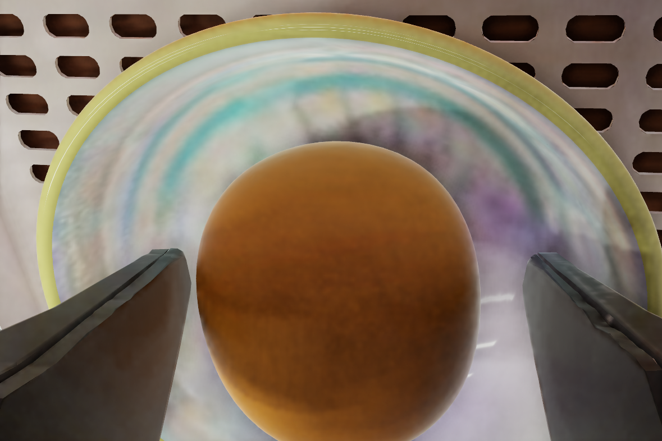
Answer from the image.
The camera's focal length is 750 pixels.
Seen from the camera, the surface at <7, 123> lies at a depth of 182 mm.
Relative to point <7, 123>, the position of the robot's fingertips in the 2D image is lower.
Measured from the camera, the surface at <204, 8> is 156 mm away.
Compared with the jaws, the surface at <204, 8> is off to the left.
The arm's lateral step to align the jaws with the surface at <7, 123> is 84 mm left.
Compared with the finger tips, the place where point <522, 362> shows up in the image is lower.
